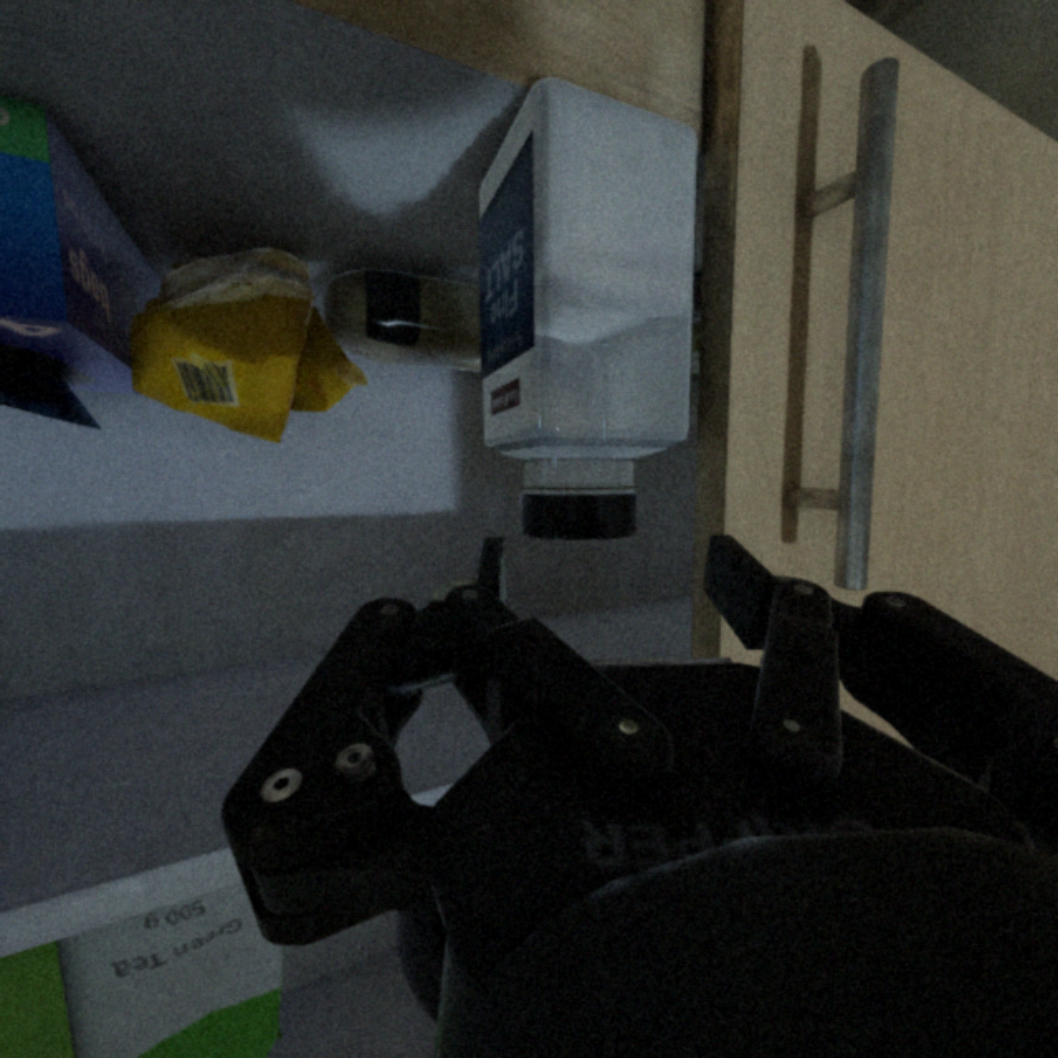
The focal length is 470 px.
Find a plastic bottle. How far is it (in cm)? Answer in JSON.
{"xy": [586, 407], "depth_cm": 17.9}
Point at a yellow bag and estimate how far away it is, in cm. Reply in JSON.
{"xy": [252, 331], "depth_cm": 23.0}
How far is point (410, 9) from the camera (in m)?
0.151
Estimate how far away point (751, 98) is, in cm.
18.9
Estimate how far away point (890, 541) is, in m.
0.260
